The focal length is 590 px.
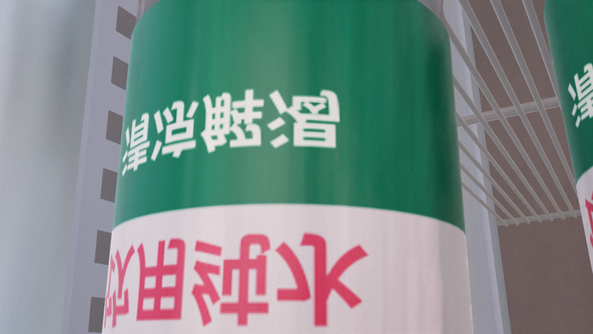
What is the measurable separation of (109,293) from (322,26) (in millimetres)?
52

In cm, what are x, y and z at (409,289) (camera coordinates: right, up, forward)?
(1.5, -1.7, 7.9)

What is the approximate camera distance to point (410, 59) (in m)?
0.091

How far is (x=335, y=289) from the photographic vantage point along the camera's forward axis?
0.075 metres

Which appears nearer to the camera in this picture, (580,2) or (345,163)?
(345,163)

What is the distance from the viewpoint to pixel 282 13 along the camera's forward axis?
8.6 centimetres

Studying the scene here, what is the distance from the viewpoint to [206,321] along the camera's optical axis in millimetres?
75

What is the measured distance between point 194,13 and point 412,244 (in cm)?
4.8

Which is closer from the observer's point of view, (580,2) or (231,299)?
(231,299)

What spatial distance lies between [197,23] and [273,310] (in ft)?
0.146

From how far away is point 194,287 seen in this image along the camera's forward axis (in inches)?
3.03

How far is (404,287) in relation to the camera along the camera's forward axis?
0.079 metres

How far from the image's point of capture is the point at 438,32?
0.100m

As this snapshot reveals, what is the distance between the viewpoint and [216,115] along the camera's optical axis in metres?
0.083

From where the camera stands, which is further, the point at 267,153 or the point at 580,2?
the point at 580,2

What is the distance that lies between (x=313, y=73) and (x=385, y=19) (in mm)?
16

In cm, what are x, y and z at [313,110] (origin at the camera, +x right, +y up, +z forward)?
(0.2, 0.8, 8.2)

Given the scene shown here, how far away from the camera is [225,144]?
81mm

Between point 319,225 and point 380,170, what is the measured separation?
0.012m

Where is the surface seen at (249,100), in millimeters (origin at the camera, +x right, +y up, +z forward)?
(-7, 9, 83)

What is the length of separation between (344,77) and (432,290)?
33 mm
